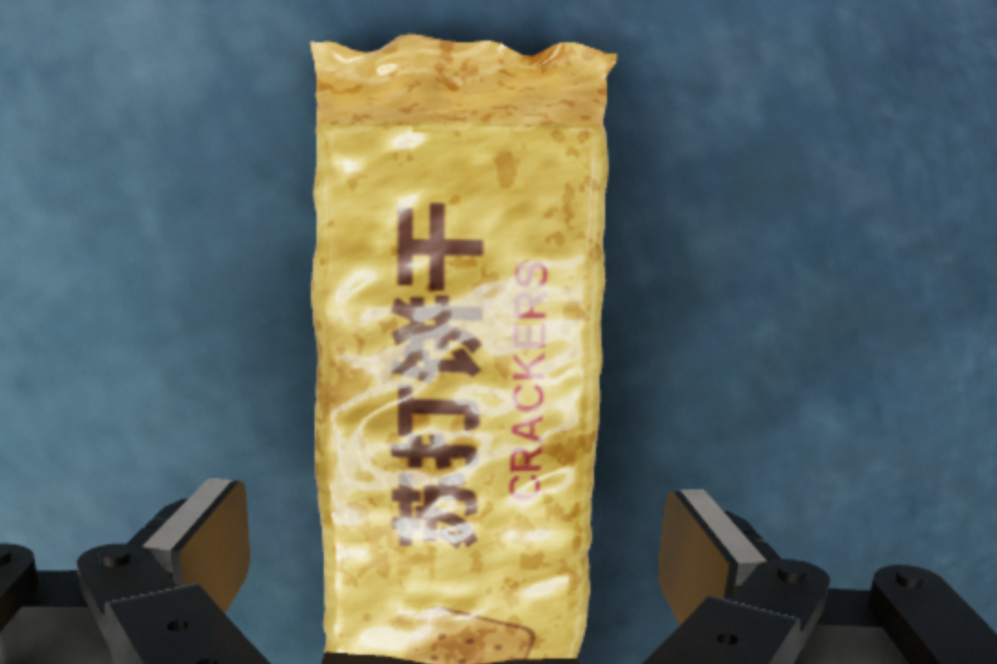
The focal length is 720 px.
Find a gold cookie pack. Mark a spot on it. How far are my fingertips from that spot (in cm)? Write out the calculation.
Where the fingertips would meet: at (454, 523), depth ≈ 14.6 cm
Gold cookie pack: at (457, 188), depth ≈ 13.2 cm
Forward = object depth − fingertip depth = 13.2 − 14.6 = -1.4 cm
Right of the fingertips ≈ 0.0 cm
Down from the fingertips ≈ -6.7 cm
Total distance = √(forward² + right² + down²) = √((-1.4)² + 0.0² + (-6.7)²) = 6.8 cm
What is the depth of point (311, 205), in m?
0.17
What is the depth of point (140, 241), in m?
0.17
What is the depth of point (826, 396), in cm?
16.8
